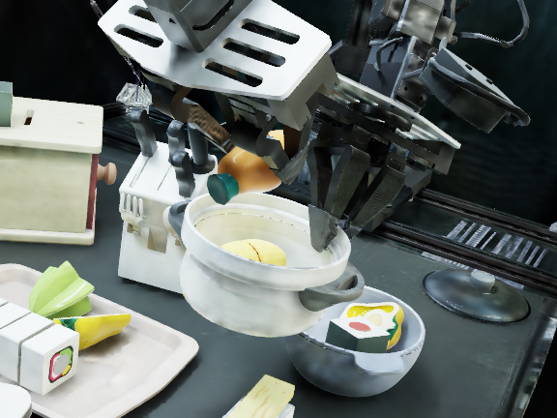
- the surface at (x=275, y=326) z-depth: 49.1 cm
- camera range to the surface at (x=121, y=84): 126.8 cm
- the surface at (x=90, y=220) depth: 79.6 cm
